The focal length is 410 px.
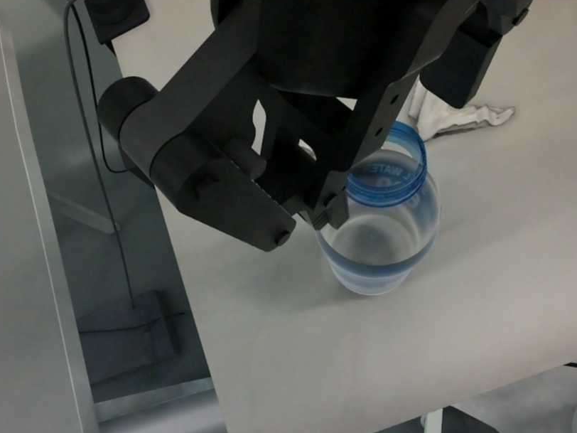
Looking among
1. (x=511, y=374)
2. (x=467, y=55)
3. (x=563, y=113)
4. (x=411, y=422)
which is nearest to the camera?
(x=467, y=55)

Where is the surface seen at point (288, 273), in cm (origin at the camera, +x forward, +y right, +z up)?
(38.1, -0.1, -5.3)

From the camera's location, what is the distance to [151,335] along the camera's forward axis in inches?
43.51

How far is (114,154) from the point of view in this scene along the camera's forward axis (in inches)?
53.40

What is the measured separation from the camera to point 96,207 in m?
1.307

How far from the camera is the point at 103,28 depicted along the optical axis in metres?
0.501

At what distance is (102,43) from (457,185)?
44.0 centimetres

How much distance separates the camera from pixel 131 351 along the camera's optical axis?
3.613ft

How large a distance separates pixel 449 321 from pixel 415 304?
0.029 m

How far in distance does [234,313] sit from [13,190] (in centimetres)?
30.7

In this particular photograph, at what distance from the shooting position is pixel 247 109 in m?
0.075

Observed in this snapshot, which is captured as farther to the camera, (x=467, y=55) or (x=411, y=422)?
(x=411, y=422)

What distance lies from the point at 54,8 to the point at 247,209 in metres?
1.964

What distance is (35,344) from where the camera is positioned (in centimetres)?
39.9

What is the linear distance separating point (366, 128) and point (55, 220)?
1.466 metres

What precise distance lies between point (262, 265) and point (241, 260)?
0.86 inches

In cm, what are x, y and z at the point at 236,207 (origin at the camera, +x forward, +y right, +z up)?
(8.1, -1.0, 0.2)

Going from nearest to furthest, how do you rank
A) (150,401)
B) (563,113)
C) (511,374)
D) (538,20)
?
(511,374) → (563,113) → (538,20) → (150,401)

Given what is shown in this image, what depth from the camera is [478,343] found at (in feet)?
1.113

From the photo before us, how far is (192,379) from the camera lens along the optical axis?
1.098 meters

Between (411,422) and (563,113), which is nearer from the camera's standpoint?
(563,113)

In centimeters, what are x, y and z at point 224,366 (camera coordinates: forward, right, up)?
(36.5, -5.8, -13.6)

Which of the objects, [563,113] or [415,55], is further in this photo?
[563,113]
